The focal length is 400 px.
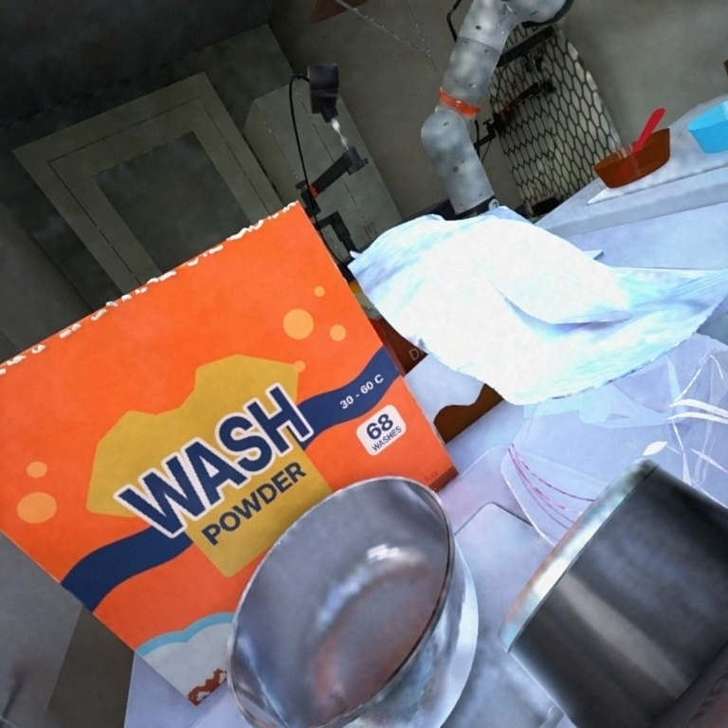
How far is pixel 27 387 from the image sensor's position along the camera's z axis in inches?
7.71

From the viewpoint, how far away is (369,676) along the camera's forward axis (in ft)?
0.657

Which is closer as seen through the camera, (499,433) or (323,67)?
(499,433)

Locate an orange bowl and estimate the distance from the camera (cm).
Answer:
(618, 174), 70.1 cm

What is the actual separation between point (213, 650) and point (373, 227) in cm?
224.1

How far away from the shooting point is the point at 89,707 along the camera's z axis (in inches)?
18.15

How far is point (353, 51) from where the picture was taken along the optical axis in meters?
1.895

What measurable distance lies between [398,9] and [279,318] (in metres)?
1.919

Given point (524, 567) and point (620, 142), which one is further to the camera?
point (620, 142)

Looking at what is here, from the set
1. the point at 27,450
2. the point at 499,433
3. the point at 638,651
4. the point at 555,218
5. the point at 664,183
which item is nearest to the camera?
the point at 638,651

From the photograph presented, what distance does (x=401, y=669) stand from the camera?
13.6 cm

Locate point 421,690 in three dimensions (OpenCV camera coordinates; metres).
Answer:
(0.021, 0.117, 0.144)

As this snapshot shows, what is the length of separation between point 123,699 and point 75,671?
0.083 meters

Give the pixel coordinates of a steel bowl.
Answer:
(398, 597)

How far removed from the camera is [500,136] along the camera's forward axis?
57.96 inches

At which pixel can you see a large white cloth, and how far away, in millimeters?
[592,319], 270 millimeters

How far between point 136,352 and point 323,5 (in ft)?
6.090

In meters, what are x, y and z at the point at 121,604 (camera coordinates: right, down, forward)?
(-0.134, 0.133, 0.222)

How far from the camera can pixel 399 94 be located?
71.87 inches

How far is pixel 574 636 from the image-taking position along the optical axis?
61 millimetres

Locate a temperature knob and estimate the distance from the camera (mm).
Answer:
[601,646], 58 mm
